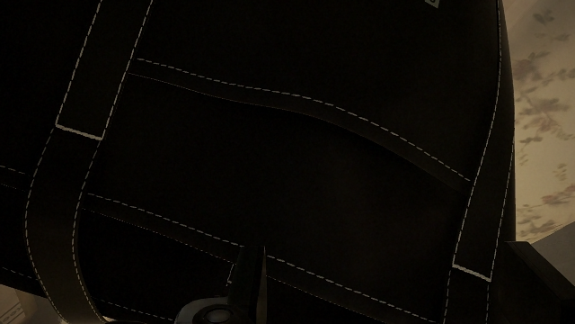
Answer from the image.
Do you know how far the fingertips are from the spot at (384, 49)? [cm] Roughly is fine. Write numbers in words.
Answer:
sixteen centimetres
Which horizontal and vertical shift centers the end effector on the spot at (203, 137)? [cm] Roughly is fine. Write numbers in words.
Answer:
eight centimetres to the left, one centimetre up
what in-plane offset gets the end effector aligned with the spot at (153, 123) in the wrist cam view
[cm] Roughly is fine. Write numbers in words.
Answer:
ten centimetres to the left, two centimetres up
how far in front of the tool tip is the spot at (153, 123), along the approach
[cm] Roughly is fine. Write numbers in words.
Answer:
fifteen centimetres
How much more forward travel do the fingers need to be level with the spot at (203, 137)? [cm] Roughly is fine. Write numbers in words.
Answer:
fourteen centimetres
